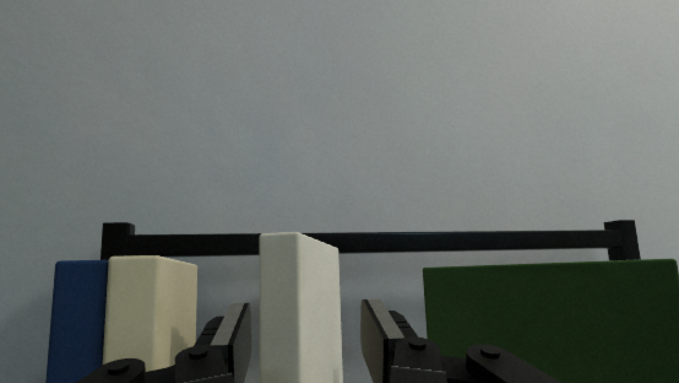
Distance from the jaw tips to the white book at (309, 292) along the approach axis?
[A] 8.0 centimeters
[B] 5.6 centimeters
[A]
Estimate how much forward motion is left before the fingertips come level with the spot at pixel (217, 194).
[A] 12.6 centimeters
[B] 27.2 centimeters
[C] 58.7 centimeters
[B]
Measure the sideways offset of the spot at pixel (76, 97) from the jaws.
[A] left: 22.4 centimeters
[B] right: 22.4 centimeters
[A]
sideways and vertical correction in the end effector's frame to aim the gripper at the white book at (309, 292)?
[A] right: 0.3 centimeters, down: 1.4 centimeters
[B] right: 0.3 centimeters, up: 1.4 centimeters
[A]
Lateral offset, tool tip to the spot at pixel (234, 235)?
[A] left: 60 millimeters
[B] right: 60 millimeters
[A]
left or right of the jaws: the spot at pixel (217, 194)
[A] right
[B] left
[B]
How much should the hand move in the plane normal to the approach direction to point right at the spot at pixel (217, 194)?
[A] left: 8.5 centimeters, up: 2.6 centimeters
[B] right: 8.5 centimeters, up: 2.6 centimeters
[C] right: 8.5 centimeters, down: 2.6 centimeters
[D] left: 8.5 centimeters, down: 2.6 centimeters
[A]
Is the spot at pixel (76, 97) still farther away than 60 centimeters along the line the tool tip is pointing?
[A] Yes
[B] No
[B]
